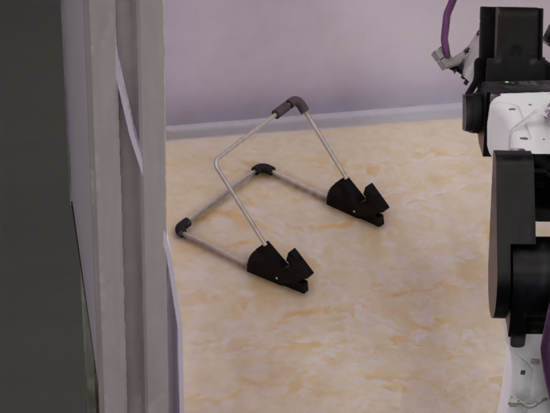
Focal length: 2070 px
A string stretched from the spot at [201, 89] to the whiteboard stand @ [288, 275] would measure 0.32 m.
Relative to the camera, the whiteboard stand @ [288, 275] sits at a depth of 2.16 m.
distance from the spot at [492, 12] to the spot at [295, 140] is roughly 0.59 m
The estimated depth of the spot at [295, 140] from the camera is 2.39 m.
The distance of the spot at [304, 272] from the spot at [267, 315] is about 0.06 m.
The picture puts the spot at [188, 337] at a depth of 2.11 m.
